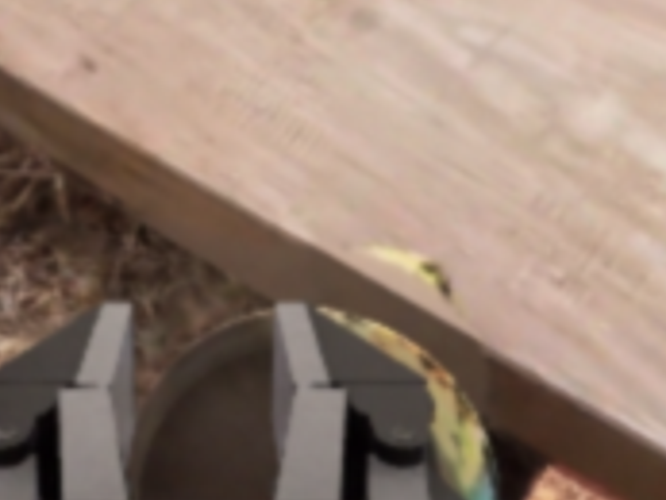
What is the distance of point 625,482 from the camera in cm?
26.0

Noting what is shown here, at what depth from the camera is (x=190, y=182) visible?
0.811 ft

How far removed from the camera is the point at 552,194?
0.851ft

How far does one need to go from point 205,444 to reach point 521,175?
135mm

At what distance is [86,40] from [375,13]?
0.104m

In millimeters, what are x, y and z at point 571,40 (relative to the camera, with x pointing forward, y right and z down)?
(288, 80, -73)

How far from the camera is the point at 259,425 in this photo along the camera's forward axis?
21.4 centimetres

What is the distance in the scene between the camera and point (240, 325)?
0.650 ft

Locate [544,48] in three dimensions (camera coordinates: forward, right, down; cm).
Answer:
(28.5, 7.1, -7.0)

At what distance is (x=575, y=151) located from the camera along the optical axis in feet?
0.878

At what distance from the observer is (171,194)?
0.861 ft

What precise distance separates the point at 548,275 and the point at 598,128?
59 millimetres

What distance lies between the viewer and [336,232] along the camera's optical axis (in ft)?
0.793

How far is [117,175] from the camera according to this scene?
274 mm

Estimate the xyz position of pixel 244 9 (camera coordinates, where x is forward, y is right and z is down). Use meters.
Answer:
(0.275, -0.034, -0.086)

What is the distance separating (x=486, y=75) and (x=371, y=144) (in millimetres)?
51

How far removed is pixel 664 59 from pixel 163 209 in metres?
0.184
